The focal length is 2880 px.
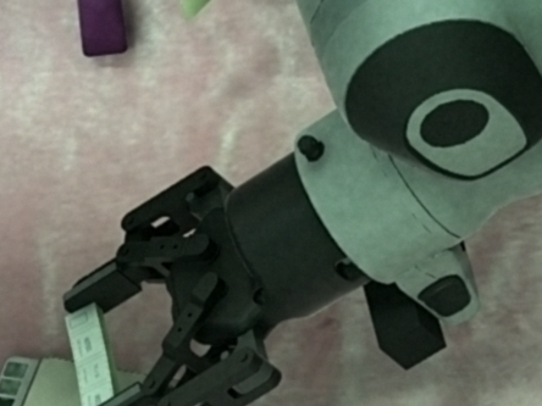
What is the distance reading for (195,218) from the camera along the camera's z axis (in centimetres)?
149.6

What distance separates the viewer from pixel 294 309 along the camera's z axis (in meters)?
1.417

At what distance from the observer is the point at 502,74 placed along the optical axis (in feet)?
4.219

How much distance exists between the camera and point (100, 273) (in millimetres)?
1492

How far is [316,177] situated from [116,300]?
16.7 centimetres

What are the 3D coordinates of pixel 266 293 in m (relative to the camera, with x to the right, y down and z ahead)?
(-0.002, 0.044, 1.409)

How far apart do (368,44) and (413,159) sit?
2.46 inches

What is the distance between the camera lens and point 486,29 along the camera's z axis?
50.33 inches

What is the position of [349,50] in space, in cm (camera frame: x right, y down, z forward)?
(3.5, -6.8, 128.9)

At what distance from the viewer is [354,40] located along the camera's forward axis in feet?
4.222

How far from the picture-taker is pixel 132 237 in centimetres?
149.8

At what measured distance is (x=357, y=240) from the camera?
4.542 feet

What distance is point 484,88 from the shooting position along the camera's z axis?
1282 millimetres

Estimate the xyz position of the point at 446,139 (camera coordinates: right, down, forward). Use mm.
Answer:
(79, -29, 1305)

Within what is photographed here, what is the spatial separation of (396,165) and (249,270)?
3.71 inches
